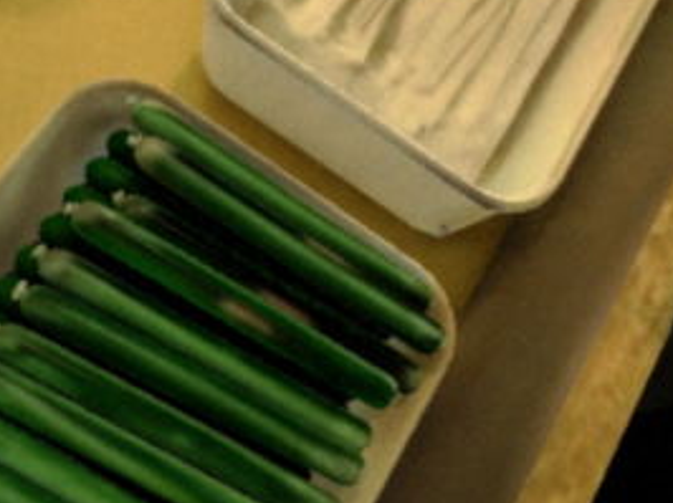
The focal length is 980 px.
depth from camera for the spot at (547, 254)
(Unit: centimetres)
Roughly 35.8 cm from the viewpoint.

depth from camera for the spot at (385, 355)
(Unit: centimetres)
Roughly 33.0 cm from the viewpoint.

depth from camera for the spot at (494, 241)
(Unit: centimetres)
Roughly 43.4 cm from the viewpoint.

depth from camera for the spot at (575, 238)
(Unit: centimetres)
Roughly 34.0 cm from the viewpoint.

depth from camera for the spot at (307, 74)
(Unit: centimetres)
Roughly 34.5 cm from the viewpoint.

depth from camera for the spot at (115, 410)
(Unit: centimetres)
Roughly 29.4 cm from the viewpoint.

